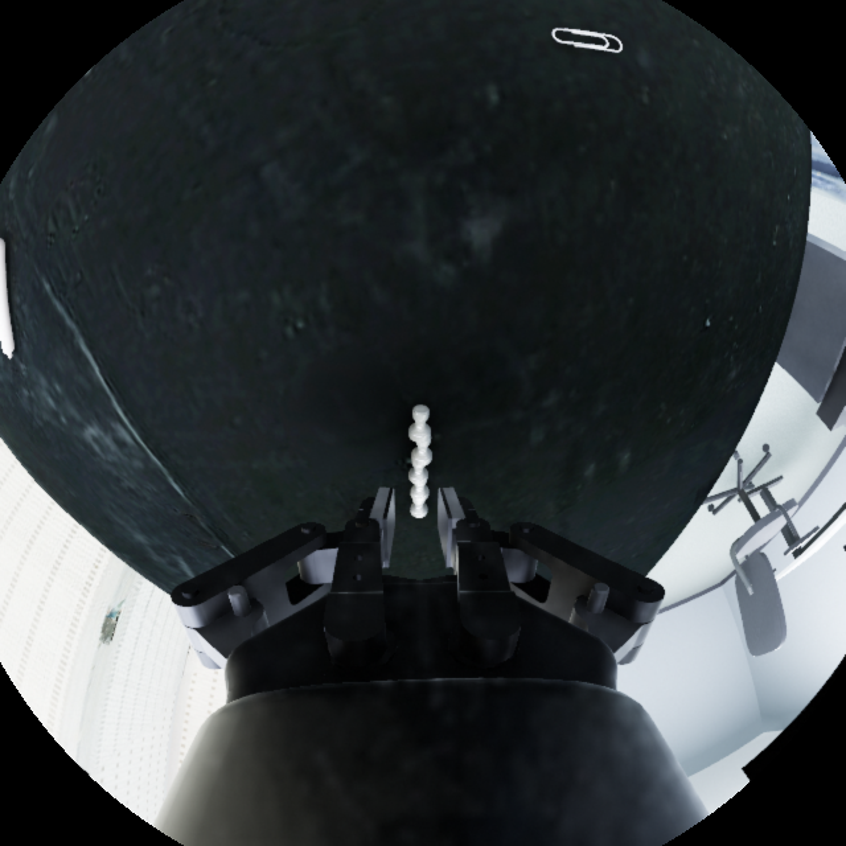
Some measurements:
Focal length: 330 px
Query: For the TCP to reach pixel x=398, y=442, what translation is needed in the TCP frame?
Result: Left by 0.9 cm; up by 2.9 cm; forward by 2.1 cm
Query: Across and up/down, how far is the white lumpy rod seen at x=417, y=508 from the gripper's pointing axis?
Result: Right by 0.1 cm; down by 1.6 cm
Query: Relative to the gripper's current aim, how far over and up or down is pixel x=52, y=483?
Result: Left by 40.6 cm; down by 3.3 cm
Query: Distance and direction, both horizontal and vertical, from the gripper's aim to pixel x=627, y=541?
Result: Right by 19.9 cm; down by 8.8 cm
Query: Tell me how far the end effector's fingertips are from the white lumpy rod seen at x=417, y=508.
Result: 4.3 cm
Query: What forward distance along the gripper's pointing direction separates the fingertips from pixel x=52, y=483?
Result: 5.6 cm
